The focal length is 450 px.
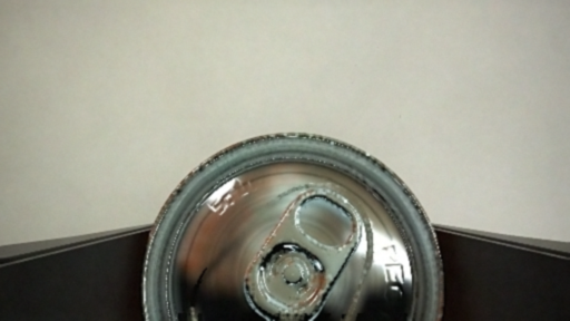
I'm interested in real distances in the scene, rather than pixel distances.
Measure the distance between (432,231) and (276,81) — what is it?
0.476 ft

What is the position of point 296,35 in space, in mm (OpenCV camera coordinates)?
(6, -62, 223)

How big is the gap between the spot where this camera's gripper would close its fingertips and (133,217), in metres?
0.102

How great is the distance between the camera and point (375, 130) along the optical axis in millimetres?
205

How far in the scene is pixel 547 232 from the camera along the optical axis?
18.9cm

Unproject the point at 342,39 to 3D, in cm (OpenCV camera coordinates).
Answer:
(2.8, -6.0, 22.2)

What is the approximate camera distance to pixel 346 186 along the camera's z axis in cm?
8.8

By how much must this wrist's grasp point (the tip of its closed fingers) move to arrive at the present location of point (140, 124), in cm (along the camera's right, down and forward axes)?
(-6.6, -3.6, 9.4)

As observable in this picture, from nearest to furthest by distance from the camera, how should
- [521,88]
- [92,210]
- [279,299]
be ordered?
[279,299] → [92,210] → [521,88]

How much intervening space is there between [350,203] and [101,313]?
46 millimetres

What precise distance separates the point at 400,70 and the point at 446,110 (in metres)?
0.029

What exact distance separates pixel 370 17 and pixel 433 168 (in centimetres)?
8.4

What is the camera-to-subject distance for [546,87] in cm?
21.3

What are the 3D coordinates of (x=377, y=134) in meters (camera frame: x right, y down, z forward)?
(0.042, -0.012, 0.204)

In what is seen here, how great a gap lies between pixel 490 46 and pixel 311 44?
88 mm

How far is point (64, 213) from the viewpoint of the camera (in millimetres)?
191

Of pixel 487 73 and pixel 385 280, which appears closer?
pixel 385 280

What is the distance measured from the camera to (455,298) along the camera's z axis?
80 mm

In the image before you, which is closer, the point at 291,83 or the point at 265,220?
the point at 265,220

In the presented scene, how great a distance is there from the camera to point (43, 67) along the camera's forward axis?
21.6 centimetres

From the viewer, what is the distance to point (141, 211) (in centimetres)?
19.1

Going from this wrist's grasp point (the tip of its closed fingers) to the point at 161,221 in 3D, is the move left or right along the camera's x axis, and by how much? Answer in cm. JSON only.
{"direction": "left", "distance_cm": 2.2}

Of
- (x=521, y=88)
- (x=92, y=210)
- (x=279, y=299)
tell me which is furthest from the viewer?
(x=521, y=88)

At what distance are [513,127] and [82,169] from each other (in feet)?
0.640

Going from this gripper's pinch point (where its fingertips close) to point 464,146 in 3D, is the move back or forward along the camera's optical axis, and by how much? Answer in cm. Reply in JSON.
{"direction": "forward", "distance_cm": 9.1}

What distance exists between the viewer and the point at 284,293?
79 mm
